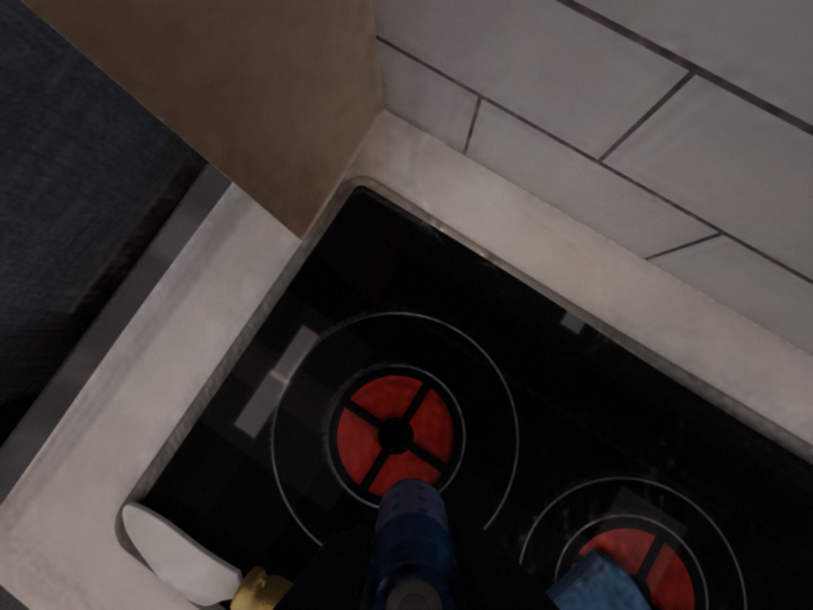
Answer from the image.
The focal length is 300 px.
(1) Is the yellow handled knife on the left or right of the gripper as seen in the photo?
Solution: left
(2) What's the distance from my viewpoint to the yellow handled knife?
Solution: about 4.8 in
